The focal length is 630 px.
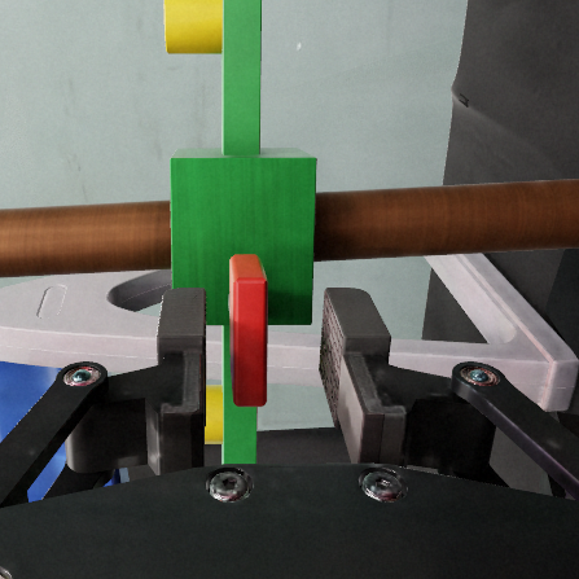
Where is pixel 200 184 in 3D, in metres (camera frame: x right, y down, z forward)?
(-0.019, -0.022, 0.125)

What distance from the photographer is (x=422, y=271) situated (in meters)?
0.787

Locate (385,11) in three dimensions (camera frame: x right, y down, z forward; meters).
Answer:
(0.091, -0.277, 0.614)

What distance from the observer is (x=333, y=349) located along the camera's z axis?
0.111 m

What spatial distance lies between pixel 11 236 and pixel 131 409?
0.062 metres

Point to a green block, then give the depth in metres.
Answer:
(238, 206), 0.128 metres

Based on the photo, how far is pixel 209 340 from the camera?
0.274m

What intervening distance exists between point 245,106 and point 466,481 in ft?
0.285

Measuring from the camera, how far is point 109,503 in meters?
0.063

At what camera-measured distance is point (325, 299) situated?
0.384 ft

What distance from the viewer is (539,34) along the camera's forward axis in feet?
0.889

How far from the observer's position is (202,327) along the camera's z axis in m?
0.103

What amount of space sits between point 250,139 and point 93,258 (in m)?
0.043

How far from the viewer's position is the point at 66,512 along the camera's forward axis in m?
0.062
